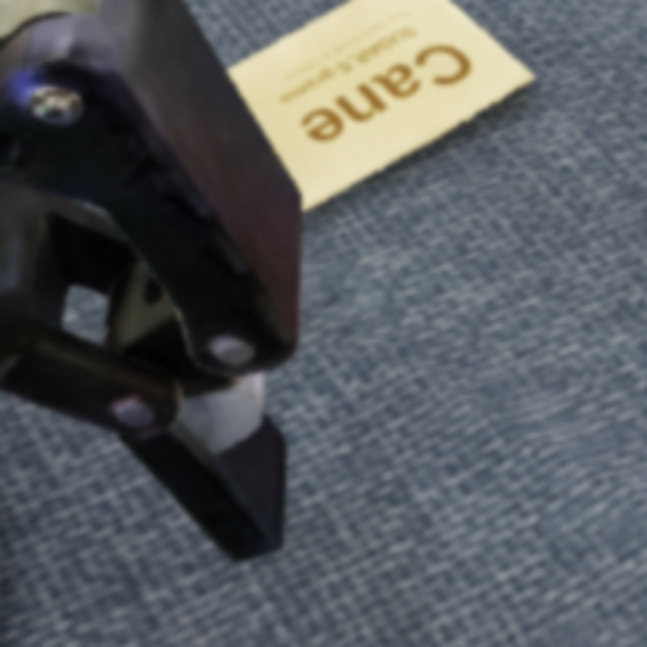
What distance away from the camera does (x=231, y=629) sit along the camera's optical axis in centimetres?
30.9

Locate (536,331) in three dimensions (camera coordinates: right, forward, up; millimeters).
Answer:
(41, 344, -2)

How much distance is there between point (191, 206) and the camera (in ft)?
0.683

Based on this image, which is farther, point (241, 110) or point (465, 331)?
point (465, 331)

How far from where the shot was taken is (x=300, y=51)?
39.5 cm

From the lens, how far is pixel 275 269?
0.226 metres

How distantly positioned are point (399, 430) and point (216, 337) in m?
0.110

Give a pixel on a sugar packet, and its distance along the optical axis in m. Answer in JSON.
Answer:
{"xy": [374, 113], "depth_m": 0.380}

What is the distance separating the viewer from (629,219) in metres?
0.360

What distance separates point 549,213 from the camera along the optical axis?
0.363 meters

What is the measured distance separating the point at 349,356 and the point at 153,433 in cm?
10.4

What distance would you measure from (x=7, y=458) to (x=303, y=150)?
0.090m

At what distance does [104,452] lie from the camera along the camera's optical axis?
1.100 ft

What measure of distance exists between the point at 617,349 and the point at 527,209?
41mm

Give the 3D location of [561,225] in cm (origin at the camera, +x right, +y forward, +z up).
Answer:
(4.9, 36.0, 2.0)

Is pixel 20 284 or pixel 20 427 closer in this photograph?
pixel 20 284

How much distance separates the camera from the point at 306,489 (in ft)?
1.069
